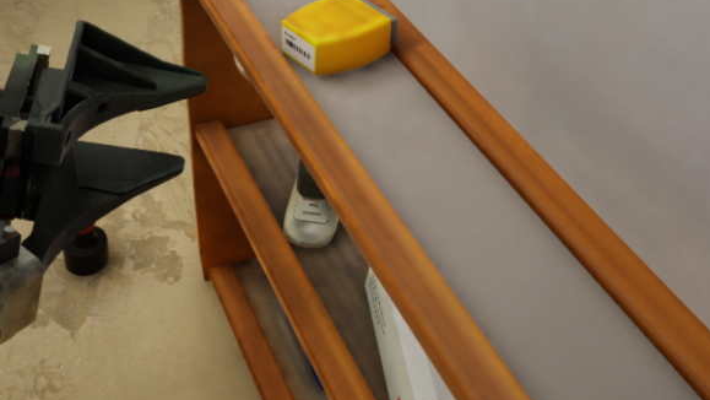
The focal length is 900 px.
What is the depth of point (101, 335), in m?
0.69
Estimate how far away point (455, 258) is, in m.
0.38
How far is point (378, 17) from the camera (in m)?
0.50
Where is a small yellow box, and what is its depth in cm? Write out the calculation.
Position in the image: (350, 22)
Opposite edges: (282, 50), (394, 17)
Size in the image = √((394 − 282)² + (50 − 17)²) = 117 px
Actual size ≈ 6.5 cm
Distance from the camera = focal length × actual size / size in the image = 900 × 6.5 / 117 = 50.0 cm
